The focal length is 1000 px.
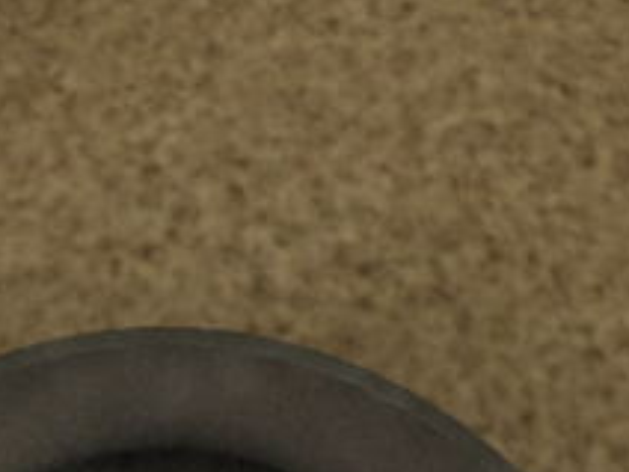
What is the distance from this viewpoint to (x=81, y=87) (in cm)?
29.0

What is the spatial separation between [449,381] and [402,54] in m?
0.100

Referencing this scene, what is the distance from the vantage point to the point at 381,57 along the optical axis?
0.306 m

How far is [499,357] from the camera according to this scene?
276 mm

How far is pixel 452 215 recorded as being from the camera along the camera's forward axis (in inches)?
11.42

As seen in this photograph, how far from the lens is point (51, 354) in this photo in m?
0.174

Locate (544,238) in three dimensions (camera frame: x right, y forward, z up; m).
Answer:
(0.063, 0.291, -0.001)

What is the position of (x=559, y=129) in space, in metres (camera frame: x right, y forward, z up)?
(0.070, 0.305, 0.030)

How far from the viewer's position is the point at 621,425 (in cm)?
27.4

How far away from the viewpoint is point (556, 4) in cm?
32.1

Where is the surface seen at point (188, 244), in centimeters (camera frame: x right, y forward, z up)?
(-3.5, 27.6, -0.2)

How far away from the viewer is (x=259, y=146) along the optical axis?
290 mm

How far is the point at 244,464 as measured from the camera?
25.2 cm
